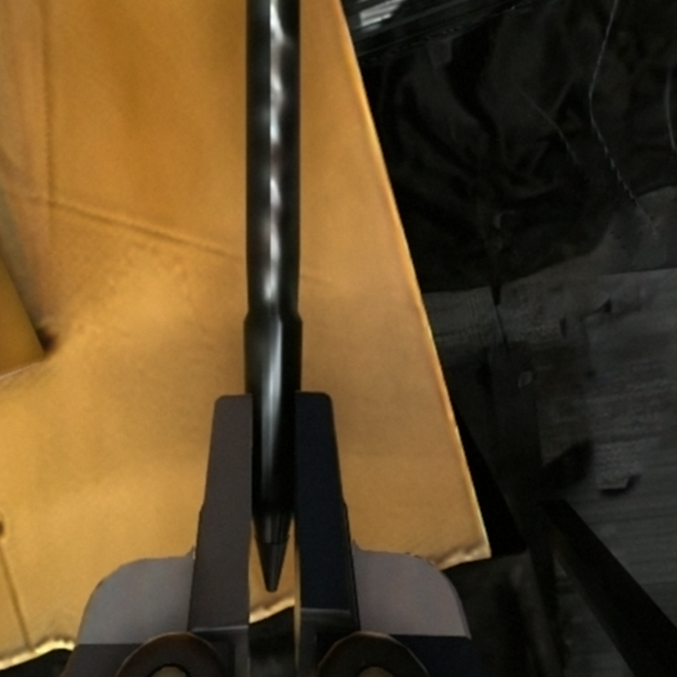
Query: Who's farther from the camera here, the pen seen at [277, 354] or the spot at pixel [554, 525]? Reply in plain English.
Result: The spot at pixel [554, 525] is the more distant one.
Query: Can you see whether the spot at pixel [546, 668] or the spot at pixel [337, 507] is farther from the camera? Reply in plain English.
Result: The spot at pixel [546, 668] lies farther out.
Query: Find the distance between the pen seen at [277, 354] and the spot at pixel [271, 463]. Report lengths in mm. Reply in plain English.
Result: Roughly 19 mm in a straight line.
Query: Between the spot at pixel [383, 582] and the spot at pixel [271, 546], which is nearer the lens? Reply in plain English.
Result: The spot at pixel [383, 582], I think.
